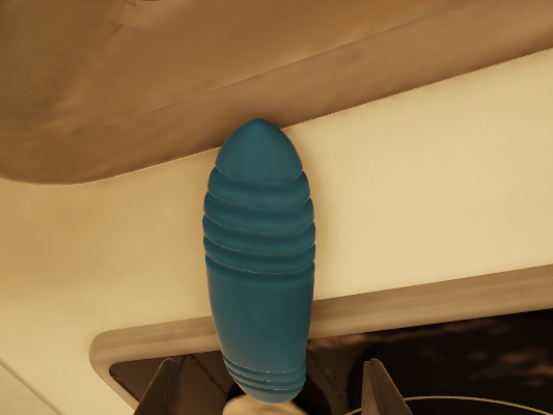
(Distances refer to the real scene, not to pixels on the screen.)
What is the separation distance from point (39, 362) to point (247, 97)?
0.438 ft

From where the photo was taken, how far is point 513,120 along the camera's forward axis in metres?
0.12

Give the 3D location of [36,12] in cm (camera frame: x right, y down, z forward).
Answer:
(-6.0, -4.9, 16.7)

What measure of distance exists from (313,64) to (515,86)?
0.111 feet

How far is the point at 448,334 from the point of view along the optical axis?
154 millimetres

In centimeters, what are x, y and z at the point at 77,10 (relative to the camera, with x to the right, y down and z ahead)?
(-5.3, -5.2, 17.6)

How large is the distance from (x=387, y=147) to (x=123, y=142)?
0.05 meters

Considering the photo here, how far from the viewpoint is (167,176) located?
0.470 feet

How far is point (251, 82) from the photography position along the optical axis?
11.9 cm

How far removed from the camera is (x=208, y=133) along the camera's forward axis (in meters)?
0.13

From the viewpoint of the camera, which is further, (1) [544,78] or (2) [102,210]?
(2) [102,210]

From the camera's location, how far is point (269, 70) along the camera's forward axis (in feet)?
0.38

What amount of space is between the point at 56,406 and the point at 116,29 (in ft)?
0.43

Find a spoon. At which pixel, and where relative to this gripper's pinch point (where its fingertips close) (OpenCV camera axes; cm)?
(252, 193), offset (-0.3, -3.7, -0.8)

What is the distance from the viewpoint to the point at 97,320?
187 millimetres

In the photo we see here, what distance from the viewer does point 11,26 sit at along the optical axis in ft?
0.53

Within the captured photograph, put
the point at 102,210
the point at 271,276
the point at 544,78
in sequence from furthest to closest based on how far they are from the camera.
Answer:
the point at 102,210 > the point at 271,276 > the point at 544,78

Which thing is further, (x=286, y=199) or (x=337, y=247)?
(x=337, y=247)
